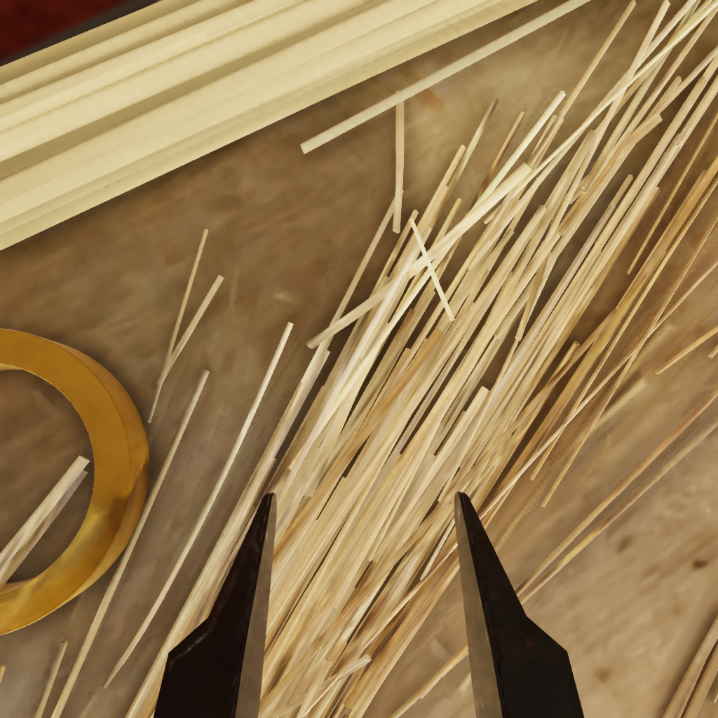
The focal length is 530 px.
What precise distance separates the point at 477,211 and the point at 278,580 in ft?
0.48

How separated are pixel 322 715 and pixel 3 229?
0.20 m

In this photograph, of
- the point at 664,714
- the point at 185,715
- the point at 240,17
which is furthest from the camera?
the point at 664,714

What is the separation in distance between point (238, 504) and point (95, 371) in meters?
0.07

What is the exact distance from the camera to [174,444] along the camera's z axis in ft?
0.66

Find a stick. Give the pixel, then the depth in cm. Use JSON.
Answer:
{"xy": [454, 310], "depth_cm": 19.8}

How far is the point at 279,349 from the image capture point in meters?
0.18

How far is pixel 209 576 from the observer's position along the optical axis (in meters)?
0.19

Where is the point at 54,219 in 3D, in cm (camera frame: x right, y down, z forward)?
(-11.3, -5.2, 19.7)

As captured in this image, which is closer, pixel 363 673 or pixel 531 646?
pixel 531 646

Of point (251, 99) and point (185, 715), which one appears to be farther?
point (251, 99)

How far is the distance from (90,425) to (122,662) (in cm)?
8.6

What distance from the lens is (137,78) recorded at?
6.77 inches

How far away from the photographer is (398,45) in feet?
0.67

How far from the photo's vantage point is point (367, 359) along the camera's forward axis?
0.19m

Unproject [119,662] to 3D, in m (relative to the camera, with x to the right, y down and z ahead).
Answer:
(-0.085, 0.108, 0.189)

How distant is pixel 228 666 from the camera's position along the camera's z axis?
0.269 ft

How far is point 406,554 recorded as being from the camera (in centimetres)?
19.7
